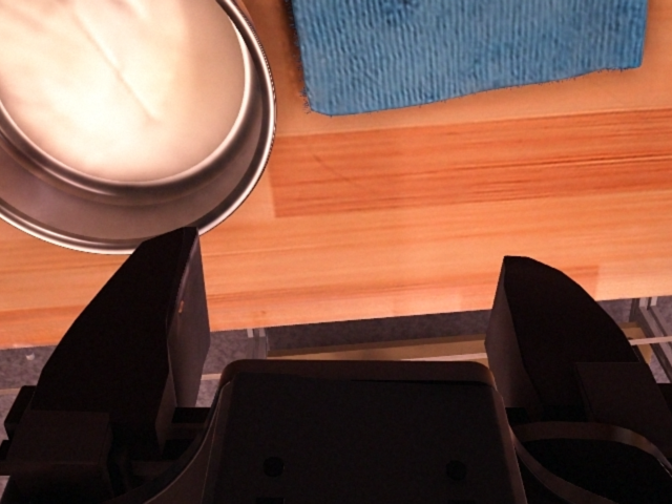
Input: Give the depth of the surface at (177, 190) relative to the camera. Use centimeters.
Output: Looks like 26.8 centimeters.
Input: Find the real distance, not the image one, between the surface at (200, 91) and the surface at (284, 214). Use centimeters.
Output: Somewhere around 5.2 centimeters.
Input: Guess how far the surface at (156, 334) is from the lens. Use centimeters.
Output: The depth is 12.0 centimeters.
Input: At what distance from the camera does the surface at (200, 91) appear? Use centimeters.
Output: 25.1 centimeters.
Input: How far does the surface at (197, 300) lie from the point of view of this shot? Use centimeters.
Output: Approximately 14.5 centimeters.
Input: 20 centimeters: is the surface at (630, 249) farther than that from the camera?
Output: Yes.
